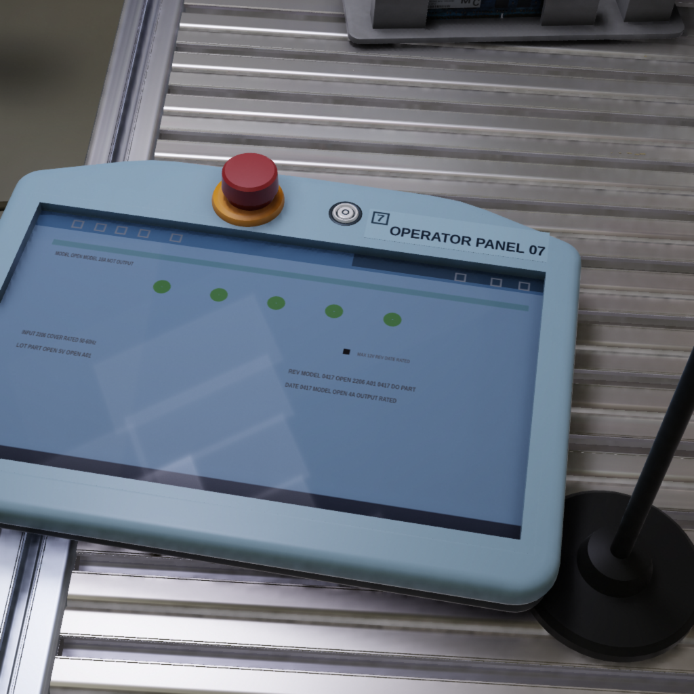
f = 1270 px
distance from camera to the touchscreen control panel at x=404, y=411 ... 23.3 inches.
distance from camera to the spot at pixel x=679, y=5 ... 33.9 inches.
distance from camera to the spot at pixel x=292, y=255 ... 25.6 inches.
distance from camera to the spot at pixel x=669, y=301 ... 26.9 inches.
